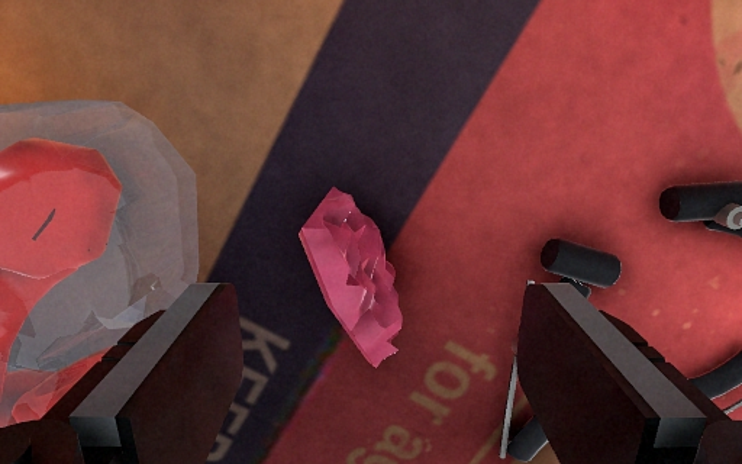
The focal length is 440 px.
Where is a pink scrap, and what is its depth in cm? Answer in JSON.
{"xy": [341, 254], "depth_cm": 11.9}
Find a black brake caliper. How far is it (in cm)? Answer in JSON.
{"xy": [713, 205], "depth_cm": 14.7}
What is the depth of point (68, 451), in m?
0.042
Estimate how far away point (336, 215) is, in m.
0.128
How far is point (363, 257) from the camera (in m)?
0.133
